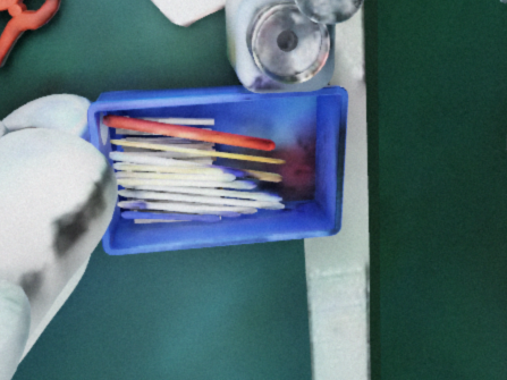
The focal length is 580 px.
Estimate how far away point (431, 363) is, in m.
0.451
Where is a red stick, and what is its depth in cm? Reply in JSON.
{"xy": [262, 142], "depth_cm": 35.2}
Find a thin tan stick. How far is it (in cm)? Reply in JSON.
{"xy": [186, 150], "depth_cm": 34.0}
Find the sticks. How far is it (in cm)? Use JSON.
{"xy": [199, 193], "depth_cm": 34.5}
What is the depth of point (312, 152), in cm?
38.3
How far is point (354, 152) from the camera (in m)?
0.391
